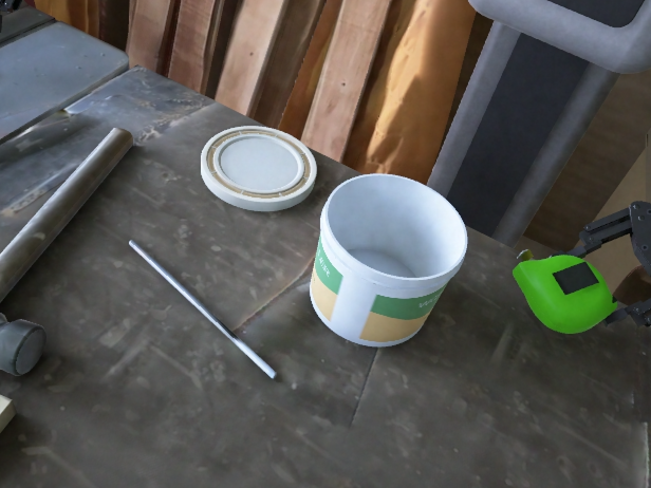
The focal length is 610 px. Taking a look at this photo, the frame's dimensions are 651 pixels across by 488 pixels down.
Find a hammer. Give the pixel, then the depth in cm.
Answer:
(7, 350), 39.4 cm

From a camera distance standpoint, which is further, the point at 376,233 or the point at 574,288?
the point at 376,233

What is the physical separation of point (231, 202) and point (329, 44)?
0.922 meters

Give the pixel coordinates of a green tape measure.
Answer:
(578,285)

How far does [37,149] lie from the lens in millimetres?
565

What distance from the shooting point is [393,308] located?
0.445m

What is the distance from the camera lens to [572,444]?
45.9cm

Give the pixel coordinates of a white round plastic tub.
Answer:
[368,274]

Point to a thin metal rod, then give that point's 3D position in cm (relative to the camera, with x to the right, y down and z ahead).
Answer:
(268, 372), at (-4.1, 9.4, 44.8)

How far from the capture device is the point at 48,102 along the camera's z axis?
1.991 ft

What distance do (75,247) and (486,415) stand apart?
35.0cm

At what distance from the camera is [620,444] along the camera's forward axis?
46.7cm

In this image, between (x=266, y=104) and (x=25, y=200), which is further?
(x=266, y=104)

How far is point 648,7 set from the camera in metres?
0.520

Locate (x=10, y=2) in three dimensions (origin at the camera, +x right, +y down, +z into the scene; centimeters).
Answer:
(-30.4, -23.3, 58.9)

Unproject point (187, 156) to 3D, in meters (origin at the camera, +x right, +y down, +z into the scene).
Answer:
(-0.134, -0.085, 0.595)

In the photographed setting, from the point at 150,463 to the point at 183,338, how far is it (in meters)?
0.096

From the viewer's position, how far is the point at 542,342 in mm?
519

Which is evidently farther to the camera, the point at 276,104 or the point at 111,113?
the point at 276,104

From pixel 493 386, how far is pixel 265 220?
0.241 metres

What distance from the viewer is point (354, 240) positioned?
1.762 feet
